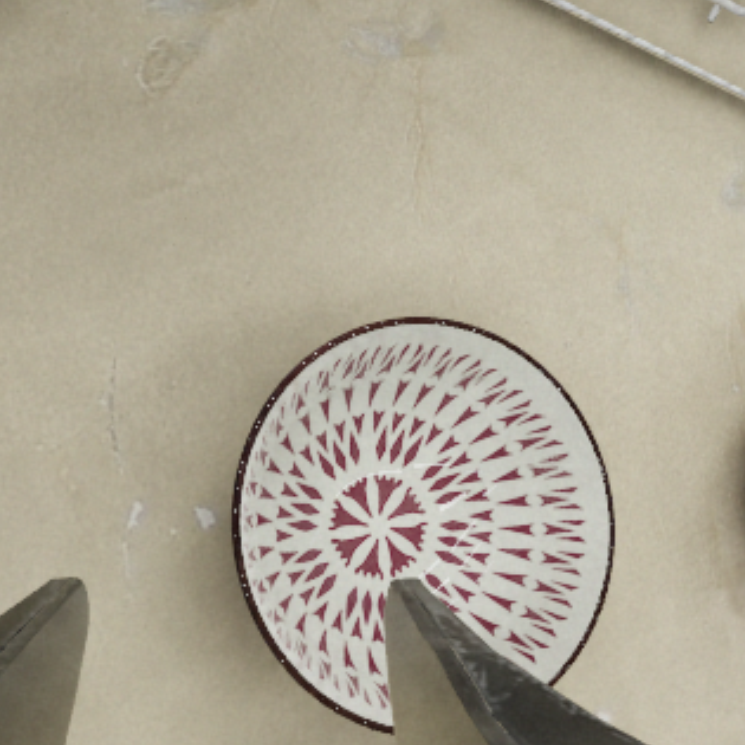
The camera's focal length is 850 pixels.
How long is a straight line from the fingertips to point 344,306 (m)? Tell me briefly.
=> 0.171m away.
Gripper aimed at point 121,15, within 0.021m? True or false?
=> false
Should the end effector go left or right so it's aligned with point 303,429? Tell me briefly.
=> Right, that's it.
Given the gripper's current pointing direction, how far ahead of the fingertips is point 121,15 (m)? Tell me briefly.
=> Around 0.217m to go.
